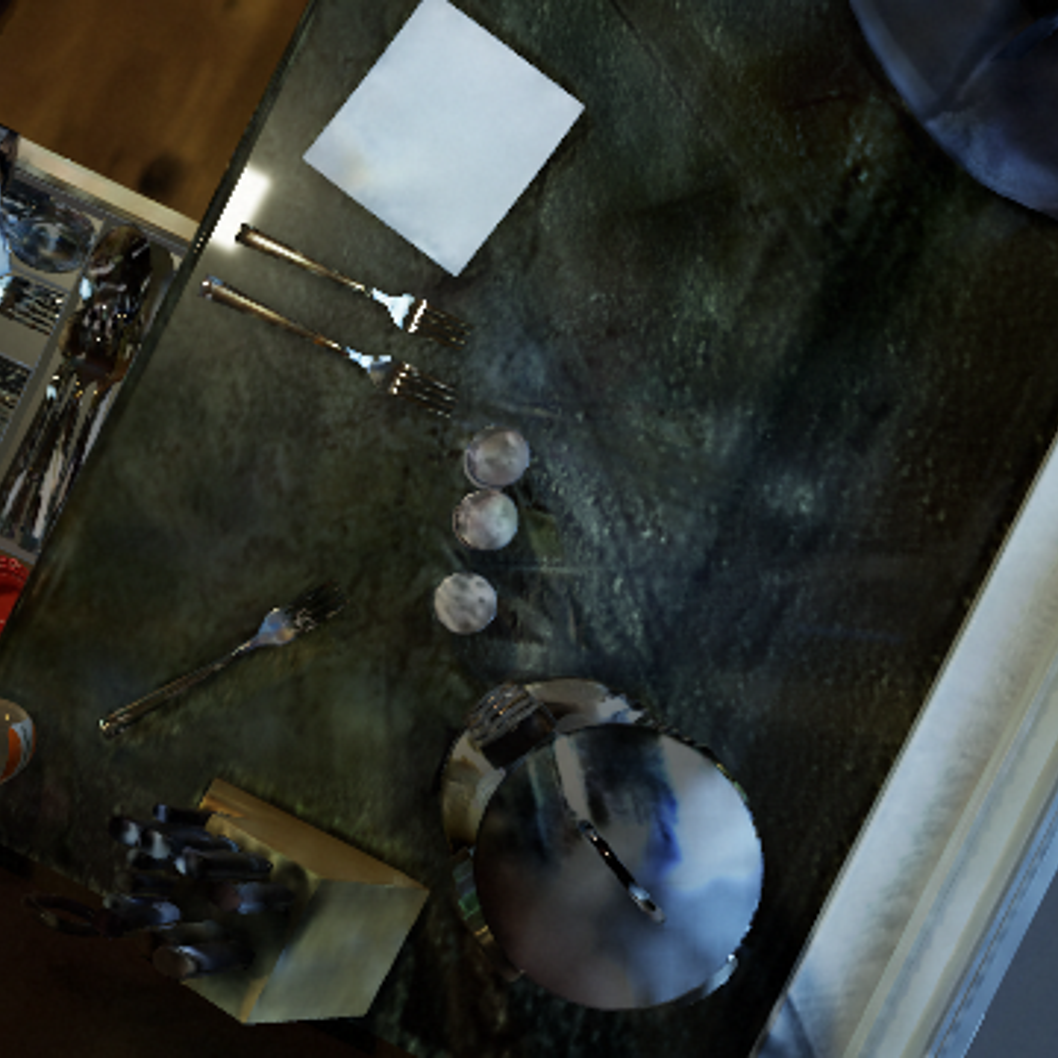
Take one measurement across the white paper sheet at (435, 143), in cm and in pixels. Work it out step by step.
Actual span ≈ 15.7 cm
Edges: (379, 218), (508, 50)
Span in pixels = √((508 - 379)² + (218 - 50)²) = 212 px
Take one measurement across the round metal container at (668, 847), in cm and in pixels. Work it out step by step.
Actual span ≈ 16.5 cm
Edges: (529, 749), (705, 983)
Span in pixels = √((705 - 529)² + (983 - 749)²) = 293 px
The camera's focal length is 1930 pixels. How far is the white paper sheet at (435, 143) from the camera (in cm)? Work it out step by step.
Depth = focal length × actual span / span in pixels = 1930 × 15.7 / 212 = 142.9 cm
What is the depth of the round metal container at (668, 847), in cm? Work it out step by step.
Depth = focal length × actual span / span in pixels = 1930 × 16.5 / 293 = 108.7 cm
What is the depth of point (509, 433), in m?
1.35
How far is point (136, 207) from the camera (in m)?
1.55
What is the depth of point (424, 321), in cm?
144.7
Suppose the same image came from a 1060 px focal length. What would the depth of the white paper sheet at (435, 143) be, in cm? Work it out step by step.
Depth = focal length × actual span / span in pixels = 1060 × 15.7 / 212 = 78.5 cm
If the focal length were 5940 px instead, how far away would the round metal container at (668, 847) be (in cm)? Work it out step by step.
Depth = focal length × actual span / span in pixels = 5940 × 16.5 / 293 = 334.5 cm
